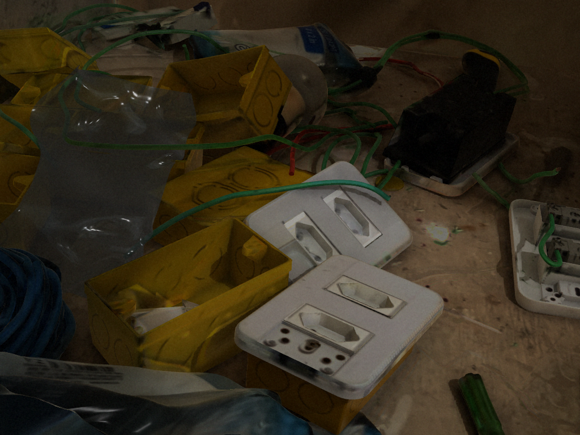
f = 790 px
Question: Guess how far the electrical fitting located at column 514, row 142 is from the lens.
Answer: approximately 71.3 cm

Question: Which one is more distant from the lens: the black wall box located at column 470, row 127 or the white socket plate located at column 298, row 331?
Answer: the black wall box

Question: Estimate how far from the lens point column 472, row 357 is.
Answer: approximately 49.7 cm

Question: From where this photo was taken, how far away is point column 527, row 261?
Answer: approximately 57.6 cm

